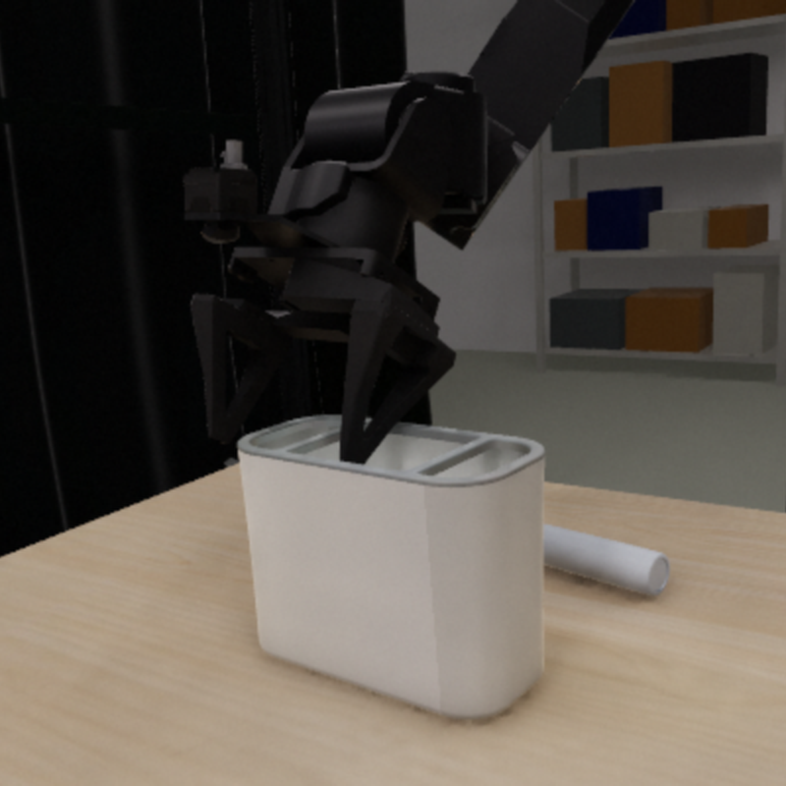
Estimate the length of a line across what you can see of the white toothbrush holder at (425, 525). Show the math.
Physical span ~ 14.4 cm
Edges: (251, 567), (541, 567)
Span in the image = 541 - 251 = 290 px
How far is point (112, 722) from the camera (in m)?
0.450
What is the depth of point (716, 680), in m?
0.455
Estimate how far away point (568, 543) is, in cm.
57.7
